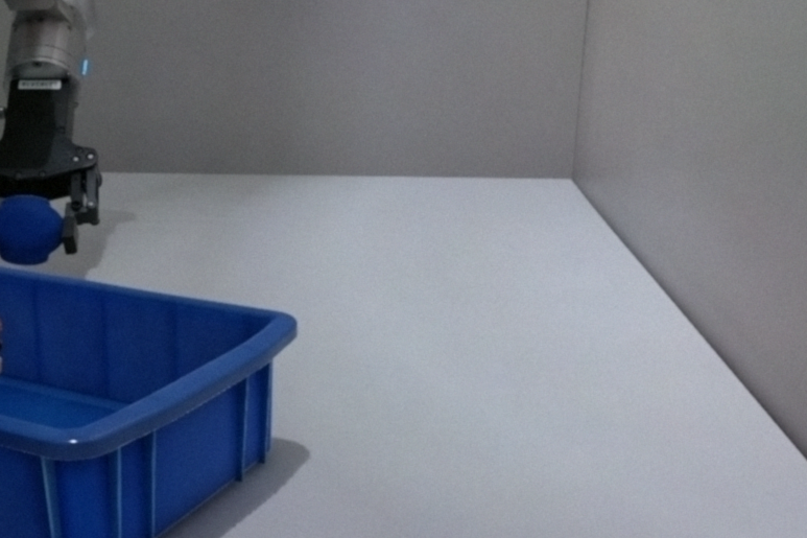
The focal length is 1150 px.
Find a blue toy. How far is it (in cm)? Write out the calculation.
Position in the image: (26, 226)
Edge pixels: (25, 195), (25, 265)
Apparent size = 265 − 195 = 70 px
Physical size ≈ 4.7 cm
Depth = focal length × physical size ÷ apparent size = 1150 × 4.7 ÷ 70 = 77.2 cm
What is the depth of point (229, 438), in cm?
55.1
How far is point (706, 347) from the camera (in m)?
0.761
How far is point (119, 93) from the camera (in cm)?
124.2
